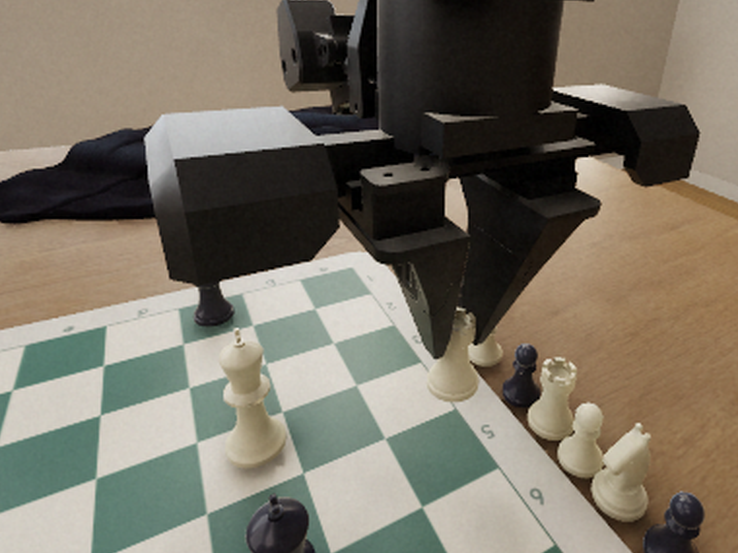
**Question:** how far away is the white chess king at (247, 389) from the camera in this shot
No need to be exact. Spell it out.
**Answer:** twenty-two centimetres

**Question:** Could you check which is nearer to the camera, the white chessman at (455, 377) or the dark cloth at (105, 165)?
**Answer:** the white chessman

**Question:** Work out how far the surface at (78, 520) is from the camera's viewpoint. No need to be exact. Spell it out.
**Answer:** twenty-three centimetres

